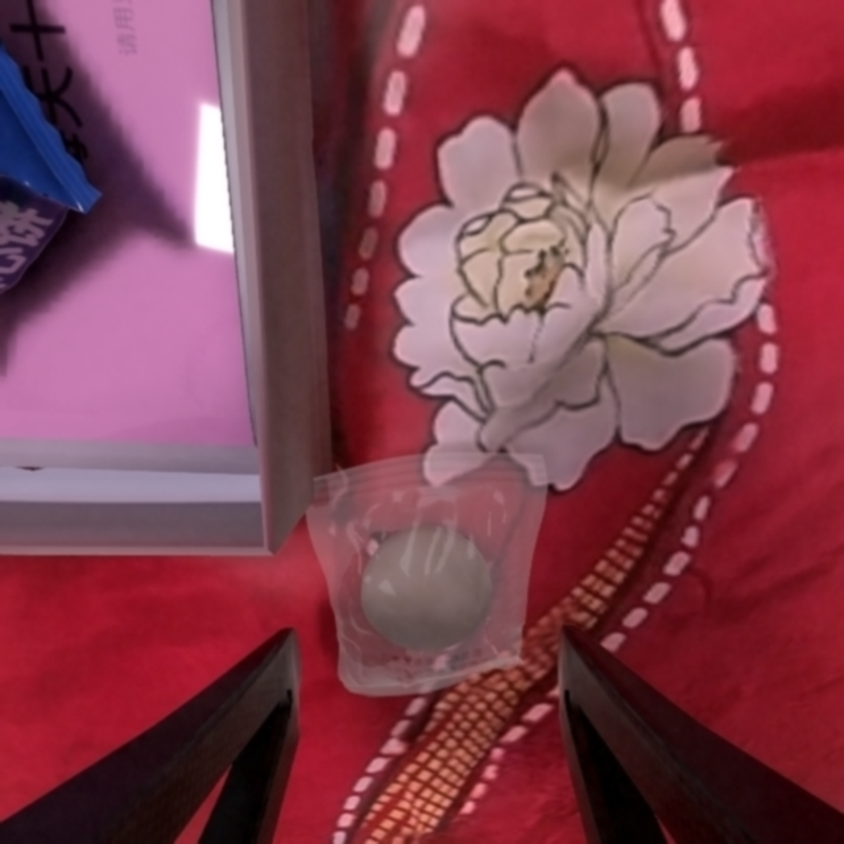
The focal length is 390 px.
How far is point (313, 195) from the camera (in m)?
0.089
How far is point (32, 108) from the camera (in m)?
0.066
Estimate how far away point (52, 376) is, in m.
0.096
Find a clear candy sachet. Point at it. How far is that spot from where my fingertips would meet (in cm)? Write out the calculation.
Where the fingertips would meet: at (424, 653), depth ≈ 9.0 cm
Clear candy sachet: at (402, 559), depth ≈ 8.8 cm
Forward = object depth − fingertip depth = 8.8 − 9.0 = -0.2 cm
Right of the fingertips ≈ -0.5 cm
Down from the fingertips ≈ -2.2 cm
Total distance = √(forward² + right² + down²) = √((-0.2)² + (-0.5)² + (-2.2)²) = 2.3 cm
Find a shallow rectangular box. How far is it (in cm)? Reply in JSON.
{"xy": [136, 520], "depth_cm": 8.3}
